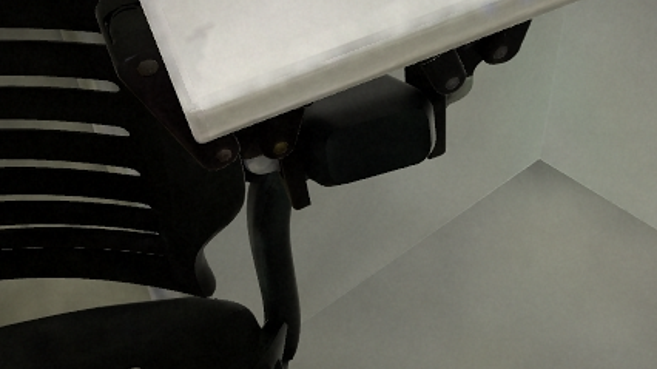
Comparing the black chair at (x=28, y=368) with the spot at pixel (x=219, y=73), the nearer to the camera is the spot at pixel (x=219, y=73).
The depth gap between the spot at pixel (x=53, y=93) and the farther spot at pixel (x=97, y=349) is 17.9 cm.
From the viewpoint of this photo, the spot at pixel (x=182, y=158) is 42.2 cm away.
The real-world distance between the black chair at (x=28, y=368) and the spot at pixel (x=198, y=289) is approximately 18.8 cm.
Of the spot at pixel (x=76, y=317) and the spot at pixel (x=360, y=138), the more remote from the camera is the spot at pixel (x=76, y=317).
